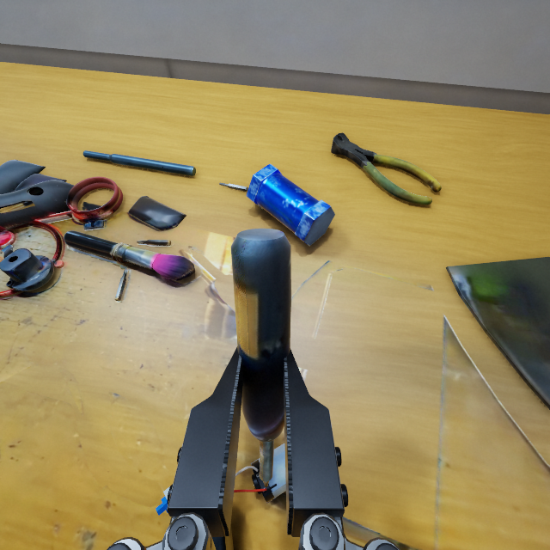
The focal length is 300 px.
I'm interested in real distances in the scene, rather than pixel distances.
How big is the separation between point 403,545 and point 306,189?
258mm

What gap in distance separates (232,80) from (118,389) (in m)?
0.362

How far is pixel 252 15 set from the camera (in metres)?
0.313

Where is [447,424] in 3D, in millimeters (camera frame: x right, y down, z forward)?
(106, 92, 187)

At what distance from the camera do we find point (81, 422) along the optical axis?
188 millimetres

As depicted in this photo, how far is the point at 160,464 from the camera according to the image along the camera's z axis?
0.581 feet

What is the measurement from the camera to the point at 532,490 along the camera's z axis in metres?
0.170

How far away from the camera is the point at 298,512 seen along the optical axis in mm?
73

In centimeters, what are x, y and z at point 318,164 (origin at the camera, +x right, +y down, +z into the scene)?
(4.3, -11.0, 30.3)

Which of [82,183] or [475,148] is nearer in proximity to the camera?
[82,183]

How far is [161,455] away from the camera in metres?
0.179

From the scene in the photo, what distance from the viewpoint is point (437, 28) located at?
0.295 metres

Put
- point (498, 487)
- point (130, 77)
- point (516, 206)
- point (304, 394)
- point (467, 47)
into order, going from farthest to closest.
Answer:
point (130, 77) → point (467, 47) → point (516, 206) → point (498, 487) → point (304, 394)

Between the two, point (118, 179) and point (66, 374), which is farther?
point (118, 179)

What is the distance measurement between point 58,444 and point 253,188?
218mm

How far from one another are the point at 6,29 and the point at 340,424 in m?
0.563

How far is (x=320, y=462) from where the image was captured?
0.265 feet
